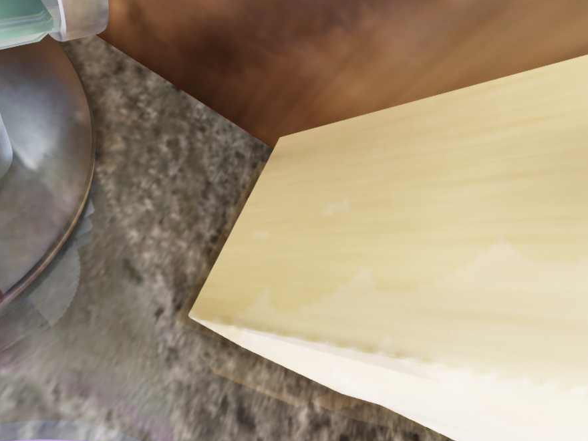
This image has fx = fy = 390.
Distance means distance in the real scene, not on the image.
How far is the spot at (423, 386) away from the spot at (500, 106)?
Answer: 10 cm
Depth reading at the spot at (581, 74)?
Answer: 12 cm
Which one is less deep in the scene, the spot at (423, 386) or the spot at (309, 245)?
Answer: The spot at (423, 386)
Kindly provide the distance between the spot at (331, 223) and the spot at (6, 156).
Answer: 12 cm
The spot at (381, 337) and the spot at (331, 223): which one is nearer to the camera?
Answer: The spot at (381, 337)
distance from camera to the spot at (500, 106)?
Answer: 13 cm
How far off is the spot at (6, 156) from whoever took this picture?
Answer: 15 cm
